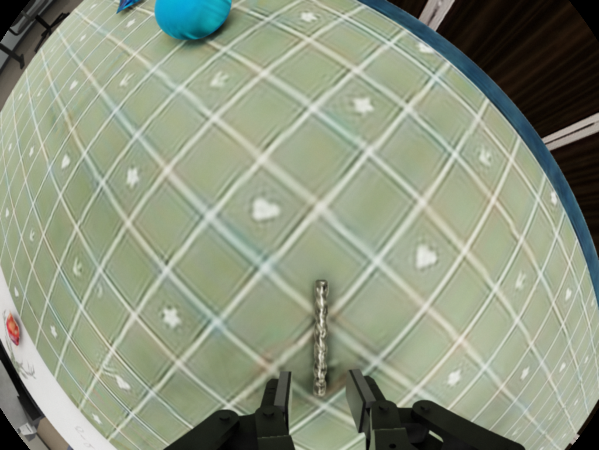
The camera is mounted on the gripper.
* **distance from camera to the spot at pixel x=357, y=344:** 13.9 cm
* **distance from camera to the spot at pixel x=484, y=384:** 13.4 cm
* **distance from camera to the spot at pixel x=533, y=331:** 13.6 cm
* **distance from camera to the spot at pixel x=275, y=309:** 14.1 cm
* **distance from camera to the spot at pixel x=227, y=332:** 14.0 cm
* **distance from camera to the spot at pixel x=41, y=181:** 15.0 cm
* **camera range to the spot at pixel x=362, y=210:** 14.5 cm
